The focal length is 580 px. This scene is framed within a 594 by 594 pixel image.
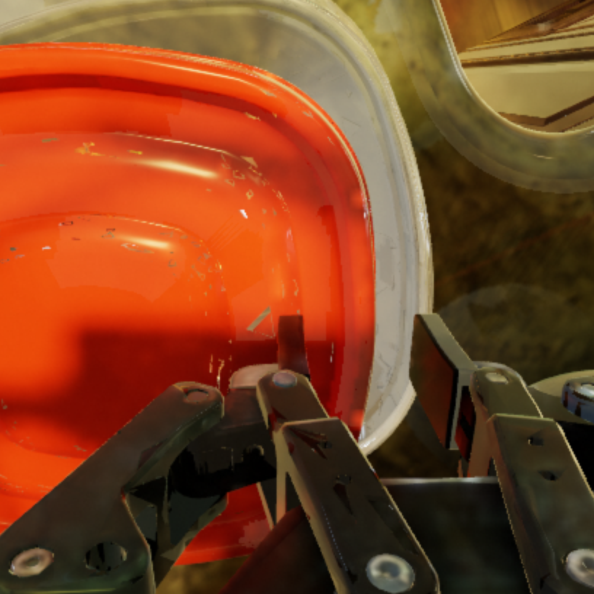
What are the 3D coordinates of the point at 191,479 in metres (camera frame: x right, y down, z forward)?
(-0.022, 0.038, 0.117)

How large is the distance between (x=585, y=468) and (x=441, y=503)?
49mm

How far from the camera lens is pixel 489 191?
0.833 feet

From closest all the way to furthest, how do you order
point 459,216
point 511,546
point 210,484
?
1. point 511,546
2. point 210,484
3. point 459,216

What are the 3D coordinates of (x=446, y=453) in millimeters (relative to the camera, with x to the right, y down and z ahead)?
(76, 81, 300)

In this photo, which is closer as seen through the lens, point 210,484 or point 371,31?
point 210,484

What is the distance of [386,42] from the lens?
23.1cm

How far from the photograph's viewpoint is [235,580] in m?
0.079

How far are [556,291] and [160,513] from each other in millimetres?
227

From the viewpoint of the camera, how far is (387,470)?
0.988 ft

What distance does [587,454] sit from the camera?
0.124 metres

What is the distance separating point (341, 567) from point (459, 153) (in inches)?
8.22

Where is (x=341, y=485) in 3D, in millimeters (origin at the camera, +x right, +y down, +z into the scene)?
(7, 28, 86)

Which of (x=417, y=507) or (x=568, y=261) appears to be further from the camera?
(x=568, y=261)

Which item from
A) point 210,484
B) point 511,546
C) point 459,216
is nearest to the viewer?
point 511,546

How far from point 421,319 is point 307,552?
0.301 ft

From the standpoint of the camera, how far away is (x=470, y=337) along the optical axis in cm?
27.7

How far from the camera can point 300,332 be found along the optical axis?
152mm

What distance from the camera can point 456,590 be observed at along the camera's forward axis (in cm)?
7.6

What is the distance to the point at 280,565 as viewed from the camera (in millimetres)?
80

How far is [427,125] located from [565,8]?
0.838 metres

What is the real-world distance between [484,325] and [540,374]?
0.135ft

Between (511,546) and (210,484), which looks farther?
(210,484)
